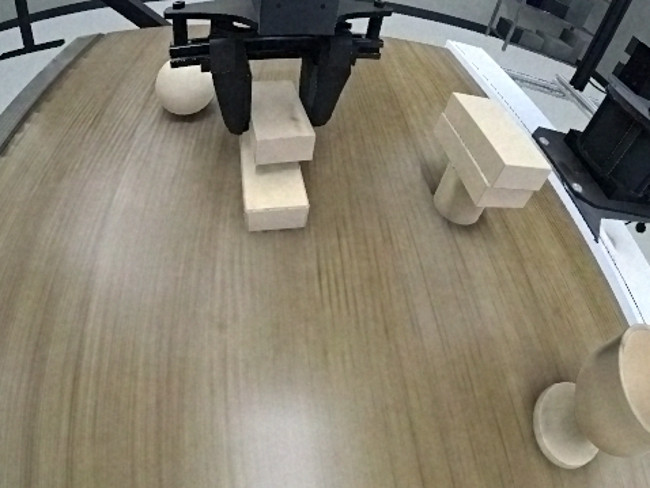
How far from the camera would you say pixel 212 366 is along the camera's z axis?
0.435 ft

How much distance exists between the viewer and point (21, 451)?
0.311ft

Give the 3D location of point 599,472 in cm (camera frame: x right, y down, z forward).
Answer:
(12.1, 10.4, 11.1)

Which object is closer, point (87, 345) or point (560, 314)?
point (87, 345)

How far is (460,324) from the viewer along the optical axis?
15.7cm

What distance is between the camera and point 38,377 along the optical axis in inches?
4.55

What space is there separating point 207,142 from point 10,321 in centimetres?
15.1

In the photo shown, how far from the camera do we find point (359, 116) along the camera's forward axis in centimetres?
25.6

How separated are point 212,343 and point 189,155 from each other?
119 mm

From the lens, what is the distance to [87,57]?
11.49 inches

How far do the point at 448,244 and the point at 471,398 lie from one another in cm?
8.3

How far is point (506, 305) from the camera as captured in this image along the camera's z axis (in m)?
0.166

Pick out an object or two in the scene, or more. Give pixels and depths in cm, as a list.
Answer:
- wooden cylinder (450, 188): 18.6 cm
- wooden cup (605, 413): 8.6 cm
- wooden block (279, 143): 16.6 cm

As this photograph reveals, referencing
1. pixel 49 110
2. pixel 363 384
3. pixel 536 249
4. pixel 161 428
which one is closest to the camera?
pixel 161 428

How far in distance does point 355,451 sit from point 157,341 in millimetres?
87

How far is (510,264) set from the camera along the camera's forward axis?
0.184 meters

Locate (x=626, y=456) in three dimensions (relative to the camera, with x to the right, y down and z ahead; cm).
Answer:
(10.2, 7.4, 8.2)

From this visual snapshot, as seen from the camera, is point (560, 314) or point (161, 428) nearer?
point (161, 428)
